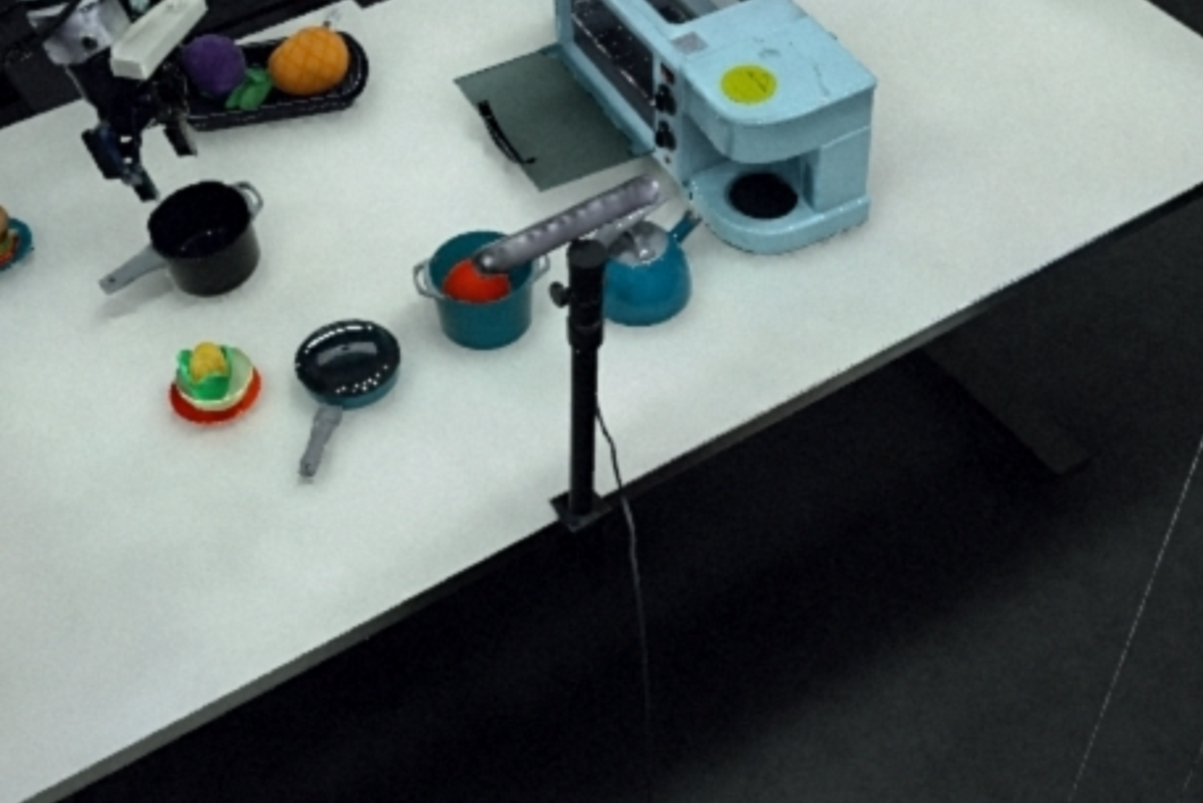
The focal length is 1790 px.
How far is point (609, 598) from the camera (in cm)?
263.0
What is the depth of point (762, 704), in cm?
249.5
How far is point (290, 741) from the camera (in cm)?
247.2
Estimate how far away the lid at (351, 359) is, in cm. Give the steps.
Physical size: about 11.3 cm
Edges: (295, 359), (400, 359)
Apparent size = 400 - 295 = 105 px
Depth = focal length * physical size / apparent size = 1790 * 11.3 / 105 = 192.6 cm
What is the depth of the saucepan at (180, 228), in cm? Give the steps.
Physical size: about 11.8 cm
Edges: (179, 289), (182, 187)
Apparent size = sqrt((182 - 179)^2 + (289 - 187)^2) = 102 px
Depth = focal length * physical size / apparent size = 1790 * 11.8 / 102 = 207.1 cm
